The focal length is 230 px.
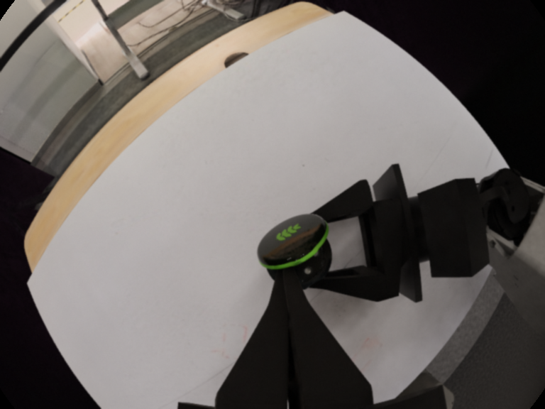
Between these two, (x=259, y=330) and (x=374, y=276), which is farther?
(x=374, y=276)

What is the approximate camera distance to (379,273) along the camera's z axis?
0.146 meters

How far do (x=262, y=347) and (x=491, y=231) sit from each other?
0.205 meters

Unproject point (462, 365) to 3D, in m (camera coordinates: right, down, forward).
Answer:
(1.162, 0.984, 0.779)

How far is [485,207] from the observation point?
0.121m

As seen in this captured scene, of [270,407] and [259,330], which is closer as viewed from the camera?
[270,407]

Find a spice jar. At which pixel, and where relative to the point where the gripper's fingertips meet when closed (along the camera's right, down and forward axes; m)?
(313, 251), offset (0.012, -0.011, -0.018)

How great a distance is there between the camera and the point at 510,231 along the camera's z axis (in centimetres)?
11.7

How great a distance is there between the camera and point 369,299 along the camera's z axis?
13.9cm

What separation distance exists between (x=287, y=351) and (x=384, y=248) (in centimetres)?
10.9

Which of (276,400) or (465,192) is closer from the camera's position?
(276,400)

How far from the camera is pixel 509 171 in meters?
0.124

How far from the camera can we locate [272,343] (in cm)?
6.4

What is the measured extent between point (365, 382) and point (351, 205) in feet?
0.392

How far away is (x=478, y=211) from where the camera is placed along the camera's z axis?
0.074 m

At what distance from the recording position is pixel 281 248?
0.349ft

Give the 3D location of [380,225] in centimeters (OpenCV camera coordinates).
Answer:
(7.5, 1.4, 14.4)

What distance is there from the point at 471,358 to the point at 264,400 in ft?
5.622
